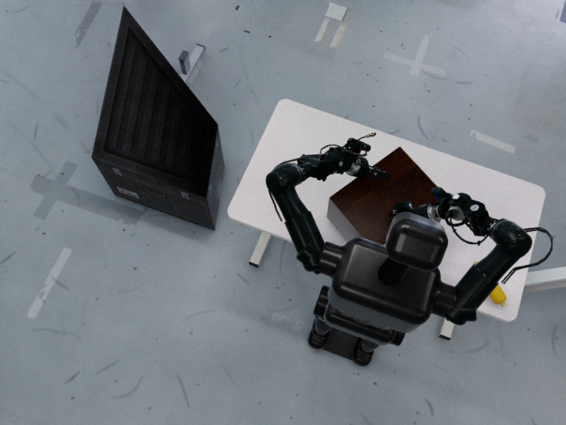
> Which one's nearer, the crate at x=180, y=154 or the spot at x=557, y=180?
Between the crate at x=180, y=154 and the spot at x=557, y=180, the lens is nearest to the crate at x=180, y=154.
> depth of the spot at x=471, y=55
The estimated depth of the spot at x=471, y=55 from the camera is 358 centimeters.
> In this picture, how far from the camera is the spot at x=251, y=122?
In camera coordinates, the spot at x=251, y=122 has a depth of 338 centimeters.
> What's the depth of the spot at x=486, y=195 in this frame?
The depth of the spot at x=486, y=195 is 243 centimeters.
> I want to know how far the spot at x=387, y=333 is from the camera.
The z-distance from the camera to the spot at x=387, y=333 is 216 centimeters.
